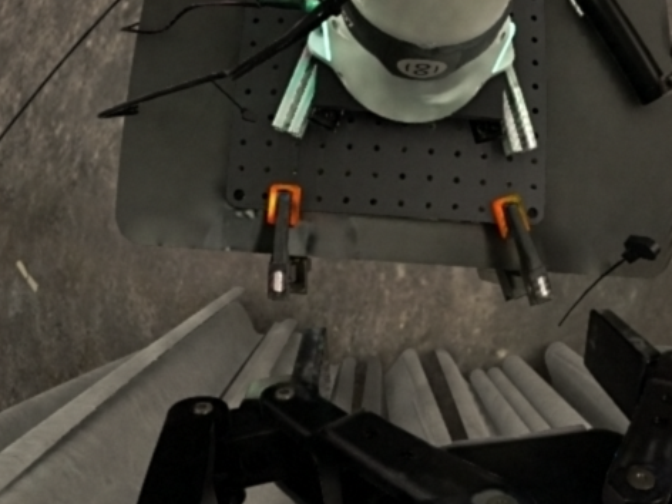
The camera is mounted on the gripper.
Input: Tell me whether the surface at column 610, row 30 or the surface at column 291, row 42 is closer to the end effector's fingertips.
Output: the surface at column 291, row 42
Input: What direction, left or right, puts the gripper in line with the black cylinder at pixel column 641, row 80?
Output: right
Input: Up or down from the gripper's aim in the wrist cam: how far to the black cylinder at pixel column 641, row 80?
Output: up: 12.4 centimetres
